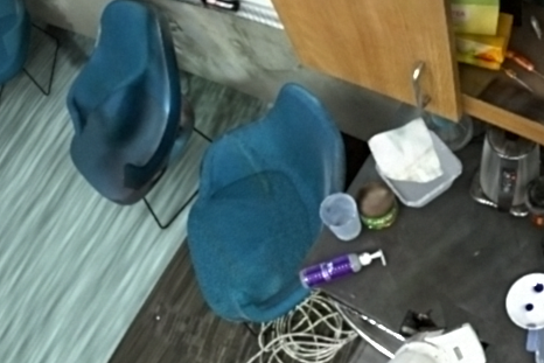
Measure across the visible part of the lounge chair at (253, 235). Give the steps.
Real size: about 83.9 cm
Edges: (228, 319), (300, 85)
Size in pixels = sqrt((300 - 228)^2 + (319 - 85)^2) = 245 px
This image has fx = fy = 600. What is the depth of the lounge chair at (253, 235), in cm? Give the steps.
Distance from the camera = focal length * real size / size in pixels = 600 * 83.9 / 245 = 205.5 cm
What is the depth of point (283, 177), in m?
2.17
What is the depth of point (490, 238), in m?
1.44
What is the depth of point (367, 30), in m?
0.91
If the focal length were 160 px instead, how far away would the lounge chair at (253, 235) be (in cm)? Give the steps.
Distance from the camera = focal length * real size / size in pixels = 160 * 83.9 / 245 = 54.8 cm
